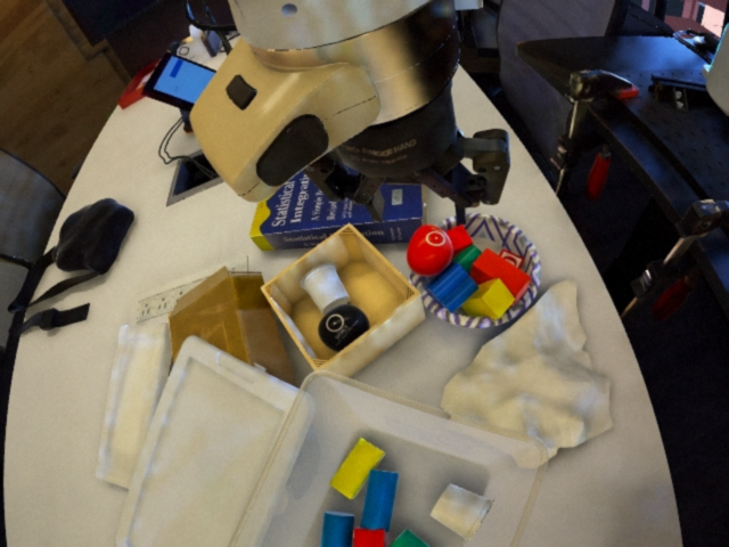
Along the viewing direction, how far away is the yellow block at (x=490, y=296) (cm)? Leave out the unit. 33.9
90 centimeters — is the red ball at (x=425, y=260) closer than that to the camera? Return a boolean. true
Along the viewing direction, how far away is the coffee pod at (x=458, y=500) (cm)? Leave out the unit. 27.0
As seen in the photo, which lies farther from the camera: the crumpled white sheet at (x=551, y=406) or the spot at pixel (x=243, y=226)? spot at pixel (x=243, y=226)
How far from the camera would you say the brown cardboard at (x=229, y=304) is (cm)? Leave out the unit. 40.7
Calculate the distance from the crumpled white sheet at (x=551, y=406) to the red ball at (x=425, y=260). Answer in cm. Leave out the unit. 19.4
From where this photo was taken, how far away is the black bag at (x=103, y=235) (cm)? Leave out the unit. 59.2
